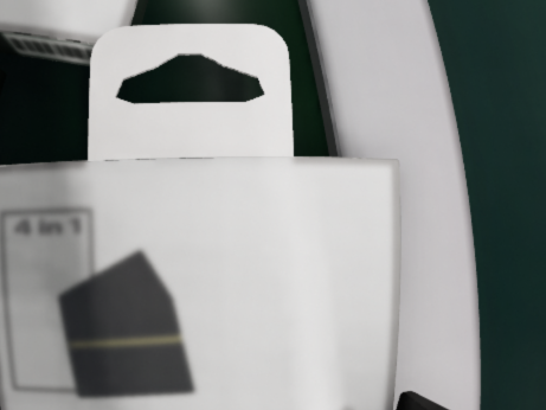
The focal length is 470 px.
Question: How far does the camera sit from the spot at pixel (345, 340)? Measure in m.
Answer: 0.103m

Question: From where this photo was taken, how far away is the spot at pixel (365, 263)? Measure in m.
Answer: 0.104m

Question: From the camera, how far is the spot at pixel (385, 376)? Measure in m.
Answer: 0.104m

Question: What is the depth value of the spot at pixel (44, 19)? Measure in m.
Answer: 0.095m

